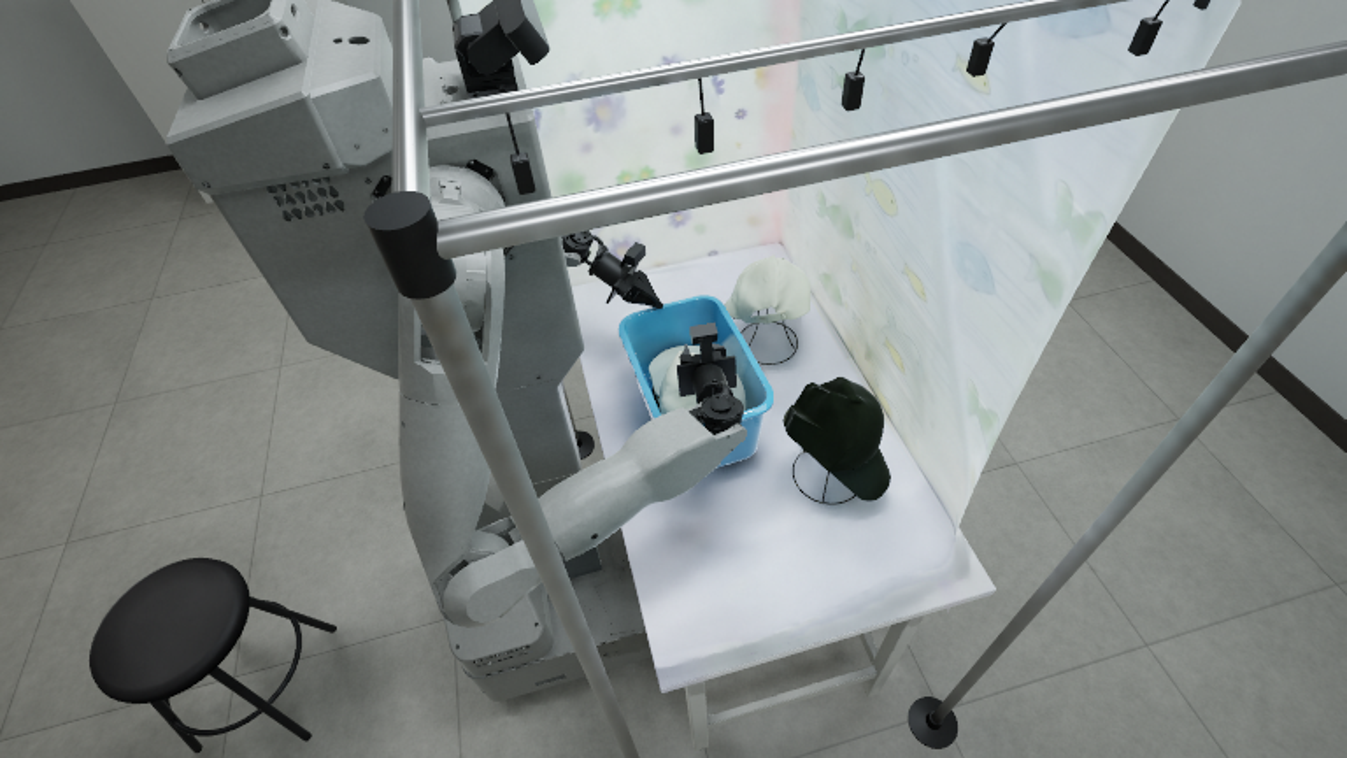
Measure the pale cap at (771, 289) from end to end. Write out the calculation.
Actual size ≈ 15.7 cm
Edges: (733, 289), (809, 289)
Size in pixels = 809 - 733 = 76 px
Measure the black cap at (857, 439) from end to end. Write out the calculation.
Actual size ≈ 21.1 cm
Edges: (803, 390), (887, 466)
Size in pixels = √((887 - 803)² + (466 - 390)²) = 113 px
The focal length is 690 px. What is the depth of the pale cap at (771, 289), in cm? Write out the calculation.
Depth = focal length · actual size / size in pixels = 690 · 15.7 / 76 = 142.5 cm
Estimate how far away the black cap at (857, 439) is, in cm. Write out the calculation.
Depth = focal length · actual size / size in pixels = 690 · 21.1 / 113 = 128.8 cm
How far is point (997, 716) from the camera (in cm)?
173.1
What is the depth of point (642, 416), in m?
1.475
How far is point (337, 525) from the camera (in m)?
2.190
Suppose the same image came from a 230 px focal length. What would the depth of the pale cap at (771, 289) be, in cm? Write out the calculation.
Depth = focal length · actual size / size in pixels = 230 · 15.7 / 76 = 47.5 cm
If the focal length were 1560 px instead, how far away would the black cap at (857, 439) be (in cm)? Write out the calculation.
Depth = focal length · actual size / size in pixels = 1560 · 21.1 / 113 = 291.3 cm
